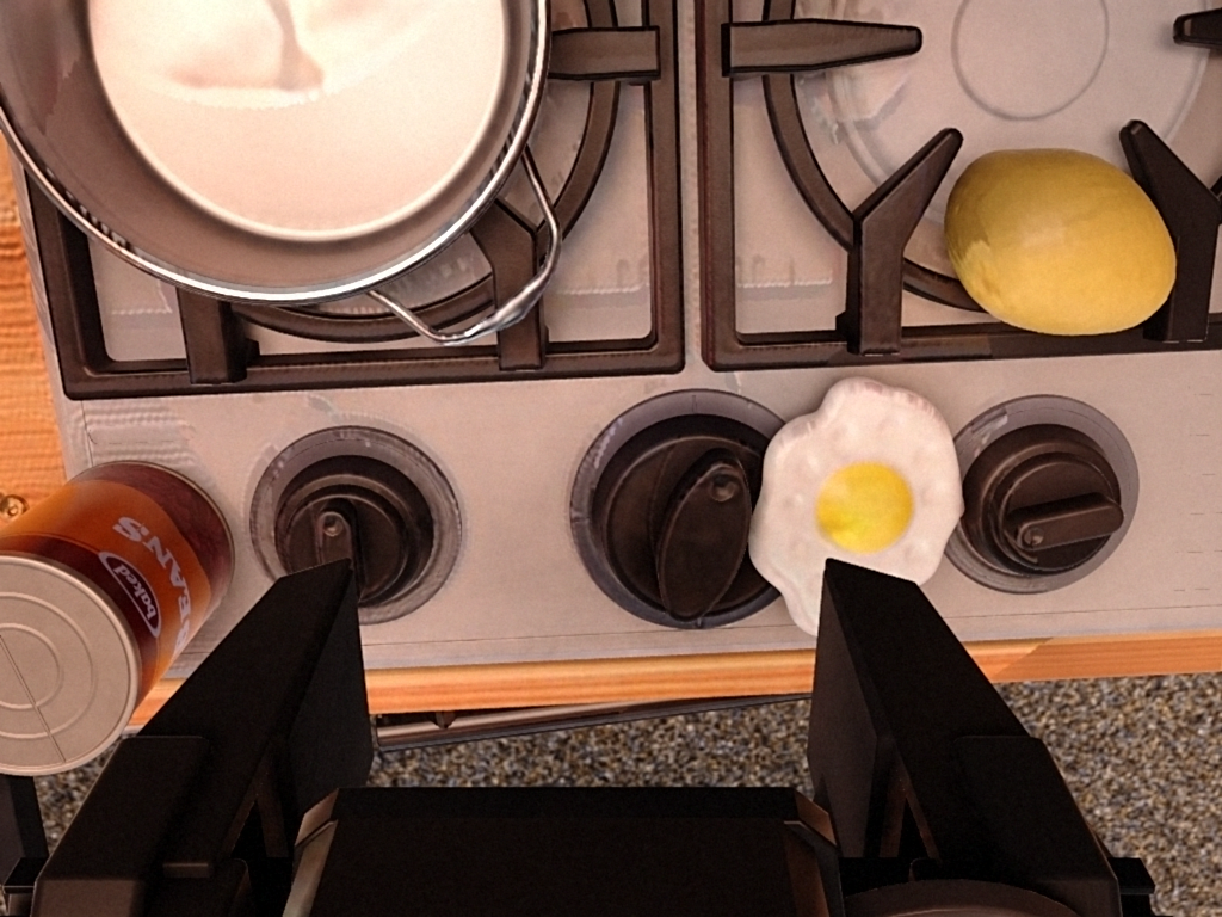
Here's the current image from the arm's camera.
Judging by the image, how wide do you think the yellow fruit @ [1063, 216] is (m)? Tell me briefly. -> Just about 0.040 m.
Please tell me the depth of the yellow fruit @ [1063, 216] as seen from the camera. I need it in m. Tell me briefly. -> Depth: 0.204 m.
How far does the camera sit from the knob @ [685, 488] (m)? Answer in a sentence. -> It's about 0.244 m away.
